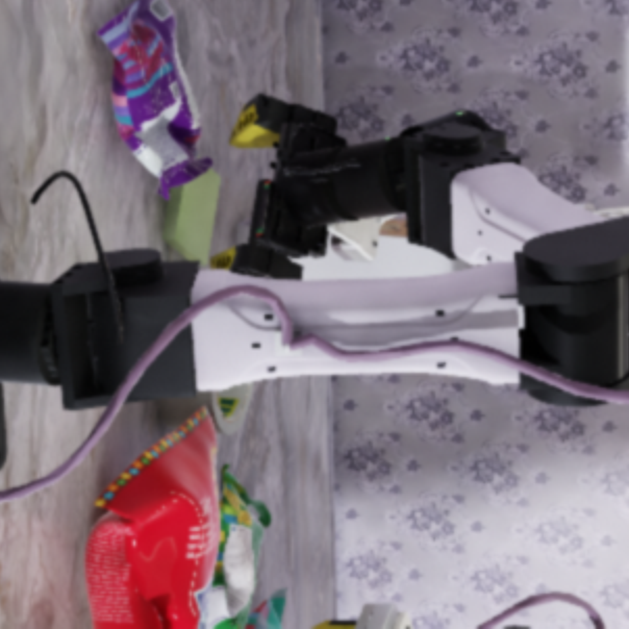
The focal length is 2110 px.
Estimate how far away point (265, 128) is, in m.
1.642
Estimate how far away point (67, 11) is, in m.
1.476
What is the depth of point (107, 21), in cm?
153.9
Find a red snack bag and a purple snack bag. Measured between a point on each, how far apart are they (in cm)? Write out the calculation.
Red snack bag: pixel (132, 559), depth ≈ 151.1 cm
Purple snack bag: pixel (130, 36), depth ≈ 152.3 cm
Gap in the image plane ≈ 37.5 cm
Depth gap = 152.3 - 151.1 = 1.2 cm
Straight-line distance = √(gap in the image plane² + depth gap²) = √(37.5² + 1.2²) = 37.5 cm
